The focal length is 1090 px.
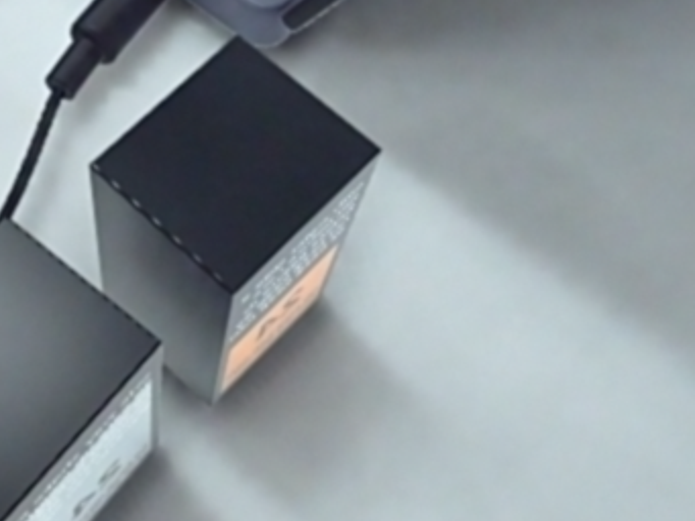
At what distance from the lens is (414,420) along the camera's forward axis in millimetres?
227

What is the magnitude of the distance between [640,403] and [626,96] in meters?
0.072

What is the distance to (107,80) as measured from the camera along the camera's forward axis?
244 millimetres

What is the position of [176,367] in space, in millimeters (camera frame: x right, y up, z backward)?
(-34, -21, -215)

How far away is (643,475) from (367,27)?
11.3 cm

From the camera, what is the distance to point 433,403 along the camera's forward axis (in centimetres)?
22.9

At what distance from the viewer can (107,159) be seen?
0.164 metres

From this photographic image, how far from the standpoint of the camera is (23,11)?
0.812 ft

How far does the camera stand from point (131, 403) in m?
0.165

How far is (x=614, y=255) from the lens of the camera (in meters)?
0.248

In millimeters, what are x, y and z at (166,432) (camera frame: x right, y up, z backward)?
(-37, -34, -216)

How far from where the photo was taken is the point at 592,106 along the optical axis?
0.262 metres
